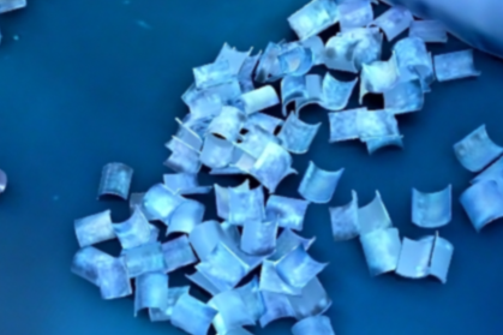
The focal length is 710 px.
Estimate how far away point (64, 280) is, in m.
0.236
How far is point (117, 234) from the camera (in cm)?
23.1
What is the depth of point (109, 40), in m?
0.288
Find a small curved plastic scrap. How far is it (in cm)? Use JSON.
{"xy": [210, 75], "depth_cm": 25.0}
